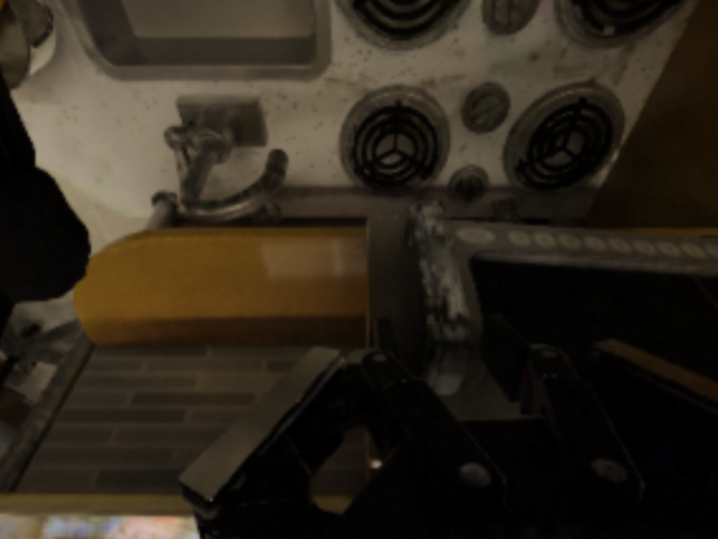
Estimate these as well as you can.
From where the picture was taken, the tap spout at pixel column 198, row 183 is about 14 inches away.
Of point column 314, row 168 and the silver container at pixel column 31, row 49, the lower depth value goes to the silver container at pixel column 31, row 49.
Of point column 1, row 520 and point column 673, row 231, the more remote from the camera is point column 673, row 231.
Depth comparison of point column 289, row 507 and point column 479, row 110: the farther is point column 479, row 110.
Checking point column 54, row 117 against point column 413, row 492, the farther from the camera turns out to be point column 54, row 117.
